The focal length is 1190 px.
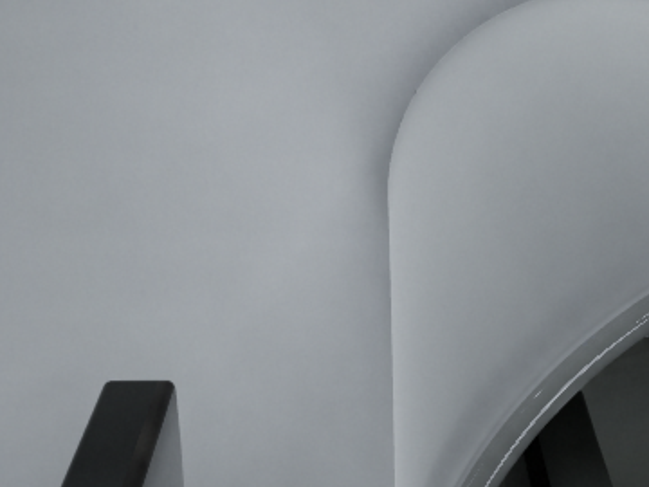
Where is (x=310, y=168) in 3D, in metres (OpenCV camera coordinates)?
(-0.002, -0.014, 0.217)

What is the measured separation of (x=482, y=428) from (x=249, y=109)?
129 millimetres

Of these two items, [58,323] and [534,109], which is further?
[58,323]

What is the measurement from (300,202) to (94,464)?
12.1 cm

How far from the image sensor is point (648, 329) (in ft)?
0.284

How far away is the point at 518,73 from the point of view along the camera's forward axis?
0.526 ft

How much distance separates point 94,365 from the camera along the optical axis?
0.231 metres

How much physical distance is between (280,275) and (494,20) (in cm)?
6.3

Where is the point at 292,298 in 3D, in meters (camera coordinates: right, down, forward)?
(-0.006, 0.010, 0.227)

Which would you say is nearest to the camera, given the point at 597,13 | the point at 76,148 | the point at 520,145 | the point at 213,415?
the point at 520,145

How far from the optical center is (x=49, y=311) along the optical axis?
0.744 feet

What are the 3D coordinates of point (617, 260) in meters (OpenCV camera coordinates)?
(0.023, 0.001, 0.093)

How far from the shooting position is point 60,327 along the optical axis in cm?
22.8

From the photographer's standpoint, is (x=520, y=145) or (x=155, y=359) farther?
(x=155, y=359)

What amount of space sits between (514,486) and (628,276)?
0.098 ft

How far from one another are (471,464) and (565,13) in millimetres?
106

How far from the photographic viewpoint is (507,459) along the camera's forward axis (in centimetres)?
9.0

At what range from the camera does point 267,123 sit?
0.703 ft

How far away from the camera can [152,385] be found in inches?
4.55

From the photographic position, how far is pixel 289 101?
0.698 feet

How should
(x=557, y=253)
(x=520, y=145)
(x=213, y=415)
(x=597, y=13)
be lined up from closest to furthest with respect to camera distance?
(x=557, y=253)
(x=520, y=145)
(x=597, y=13)
(x=213, y=415)

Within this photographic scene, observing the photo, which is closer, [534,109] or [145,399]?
[145,399]

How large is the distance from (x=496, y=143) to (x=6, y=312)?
0.120m
